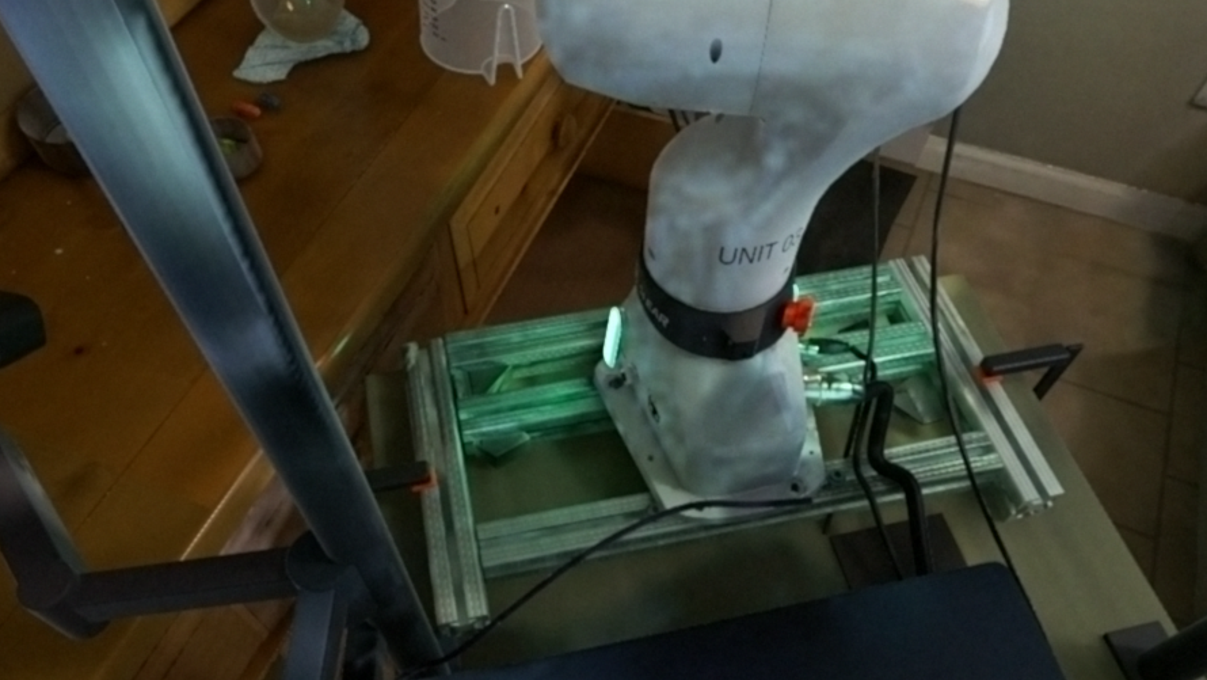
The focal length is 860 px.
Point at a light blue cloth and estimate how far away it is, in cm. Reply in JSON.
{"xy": [271, 49], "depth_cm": 89.7}
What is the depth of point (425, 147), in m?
0.828
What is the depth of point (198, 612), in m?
0.717
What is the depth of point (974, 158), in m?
2.002
